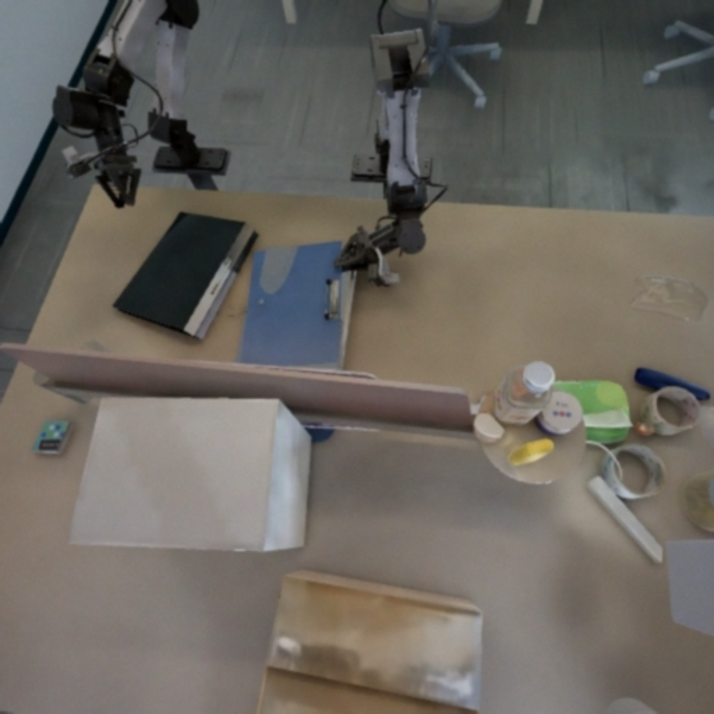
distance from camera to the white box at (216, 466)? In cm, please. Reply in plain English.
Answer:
In this image, the depth of the white box at (216, 466) is roughly 66.6 centimetres.
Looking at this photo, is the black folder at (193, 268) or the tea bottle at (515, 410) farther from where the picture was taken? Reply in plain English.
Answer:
Measured from the camera, the farther of the black folder at (193, 268) and the tea bottle at (515, 410) is the black folder.
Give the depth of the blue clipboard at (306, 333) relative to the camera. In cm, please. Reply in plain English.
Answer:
The blue clipboard at (306, 333) is at a depth of 100.5 centimetres.
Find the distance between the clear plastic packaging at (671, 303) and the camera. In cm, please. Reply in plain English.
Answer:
By my estimate, the clear plastic packaging at (671, 303) is 99.3 centimetres from the camera.
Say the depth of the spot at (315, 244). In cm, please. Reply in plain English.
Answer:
Looking through the camera, the spot at (315, 244) is about 109.7 centimetres away.
